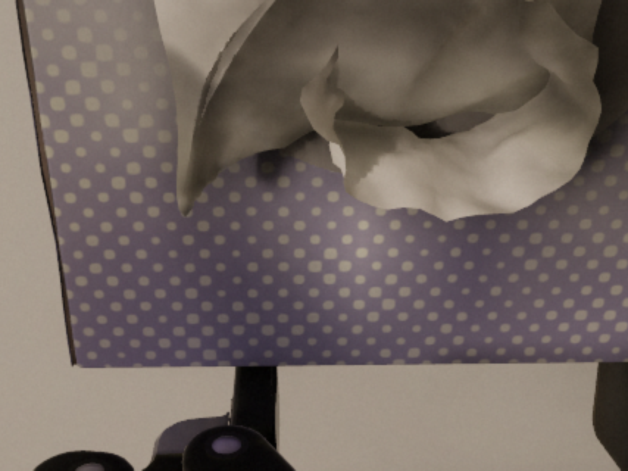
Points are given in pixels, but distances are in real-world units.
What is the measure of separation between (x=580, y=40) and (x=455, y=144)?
0.026m

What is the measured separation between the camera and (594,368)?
0.310m

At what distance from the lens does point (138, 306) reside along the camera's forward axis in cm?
13.2

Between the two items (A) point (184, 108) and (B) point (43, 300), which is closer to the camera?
(A) point (184, 108)

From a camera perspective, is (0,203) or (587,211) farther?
(0,203)

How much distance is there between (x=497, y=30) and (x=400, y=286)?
51 millimetres

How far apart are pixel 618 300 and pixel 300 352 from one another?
0.054 m

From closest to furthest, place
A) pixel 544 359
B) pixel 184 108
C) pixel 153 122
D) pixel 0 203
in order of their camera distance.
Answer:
pixel 184 108 < pixel 153 122 < pixel 544 359 < pixel 0 203

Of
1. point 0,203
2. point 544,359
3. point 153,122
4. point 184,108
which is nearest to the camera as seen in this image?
point 184,108

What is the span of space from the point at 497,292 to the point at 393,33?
0.062 meters

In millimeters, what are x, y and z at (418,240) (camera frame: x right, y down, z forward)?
(17, 1, 129)

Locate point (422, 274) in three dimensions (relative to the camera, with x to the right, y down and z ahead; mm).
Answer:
(18, 6, 132)

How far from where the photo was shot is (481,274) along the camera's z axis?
0.435 feet

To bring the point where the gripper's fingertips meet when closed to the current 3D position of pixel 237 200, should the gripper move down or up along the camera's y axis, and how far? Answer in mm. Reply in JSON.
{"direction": "up", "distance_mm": 32}

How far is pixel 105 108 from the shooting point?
0.115 meters

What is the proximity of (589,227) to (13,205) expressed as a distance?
0.649ft

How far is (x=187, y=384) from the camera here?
306mm

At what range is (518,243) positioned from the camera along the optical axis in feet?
0.426

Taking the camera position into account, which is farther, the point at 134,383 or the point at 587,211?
the point at 134,383

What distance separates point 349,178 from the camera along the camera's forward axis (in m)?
0.100

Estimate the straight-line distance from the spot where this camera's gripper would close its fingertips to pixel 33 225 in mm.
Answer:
160

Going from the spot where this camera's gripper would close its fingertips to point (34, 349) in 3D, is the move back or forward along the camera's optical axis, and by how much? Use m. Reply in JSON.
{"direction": "forward", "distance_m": 0.128}

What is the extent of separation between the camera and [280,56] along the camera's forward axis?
3.47 inches

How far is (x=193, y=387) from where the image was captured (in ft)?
1.007

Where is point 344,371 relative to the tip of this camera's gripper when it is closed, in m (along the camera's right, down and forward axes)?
(-0.012, 0.025, 0.140)

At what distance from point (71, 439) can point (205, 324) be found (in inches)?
8.22

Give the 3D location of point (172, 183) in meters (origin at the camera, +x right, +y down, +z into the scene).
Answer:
(-0.022, -0.008, 0.122)
